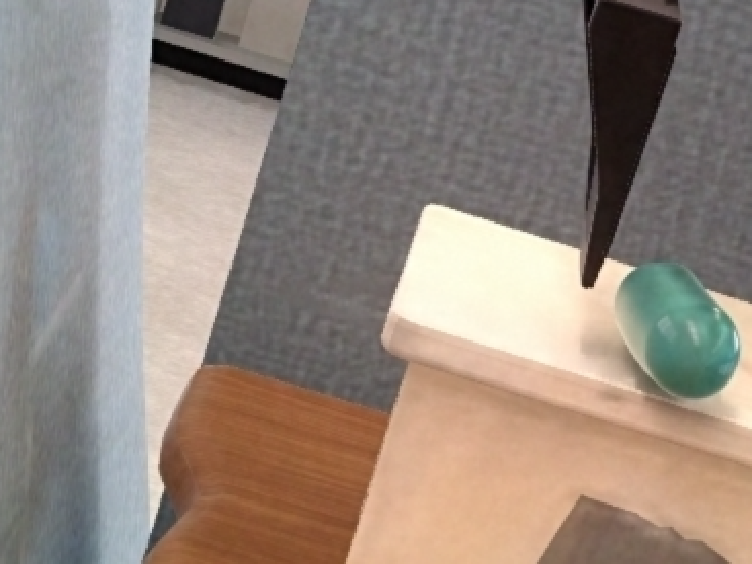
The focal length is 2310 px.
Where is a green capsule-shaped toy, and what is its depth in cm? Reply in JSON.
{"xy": [687, 349], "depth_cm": 55.8}
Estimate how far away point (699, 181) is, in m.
0.843
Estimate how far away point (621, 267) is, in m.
0.712
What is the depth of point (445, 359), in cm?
57.4
